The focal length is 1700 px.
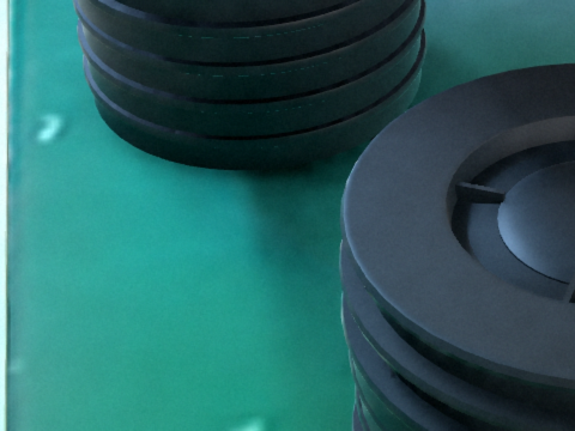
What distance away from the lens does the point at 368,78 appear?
20.44 inches

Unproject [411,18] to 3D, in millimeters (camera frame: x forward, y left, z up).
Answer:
(532, -39, 62)

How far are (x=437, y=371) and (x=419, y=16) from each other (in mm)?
227

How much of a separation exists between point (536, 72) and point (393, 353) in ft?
0.300

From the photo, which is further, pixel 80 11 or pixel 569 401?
pixel 80 11

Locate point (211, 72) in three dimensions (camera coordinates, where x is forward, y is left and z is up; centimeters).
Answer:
(50.3, 2.2, 4.2)

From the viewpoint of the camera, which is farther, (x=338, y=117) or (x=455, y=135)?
(x=338, y=117)

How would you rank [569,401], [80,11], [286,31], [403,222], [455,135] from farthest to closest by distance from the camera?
[80,11]
[286,31]
[455,135]
[403,222]
[569,401]

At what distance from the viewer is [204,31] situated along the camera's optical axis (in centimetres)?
49.4

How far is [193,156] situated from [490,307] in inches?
8.21

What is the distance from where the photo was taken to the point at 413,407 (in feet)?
1.144

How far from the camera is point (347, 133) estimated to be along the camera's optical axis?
52.9 cm

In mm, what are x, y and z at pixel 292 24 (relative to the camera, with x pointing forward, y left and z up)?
(494, -2, 56)

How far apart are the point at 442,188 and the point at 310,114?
15.5cm

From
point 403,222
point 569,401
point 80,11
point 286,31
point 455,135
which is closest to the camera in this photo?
point 569,401

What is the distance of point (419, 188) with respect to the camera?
1.203 feet

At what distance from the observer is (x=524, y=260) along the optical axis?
1.158 ft

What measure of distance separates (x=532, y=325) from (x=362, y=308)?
0.042 metres

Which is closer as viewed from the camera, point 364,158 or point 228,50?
point 364,158

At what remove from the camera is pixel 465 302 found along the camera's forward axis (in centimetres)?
33.6

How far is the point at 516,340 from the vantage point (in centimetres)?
32.6

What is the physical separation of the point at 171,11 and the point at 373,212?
0.157 m

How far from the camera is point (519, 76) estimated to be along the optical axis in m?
0.400
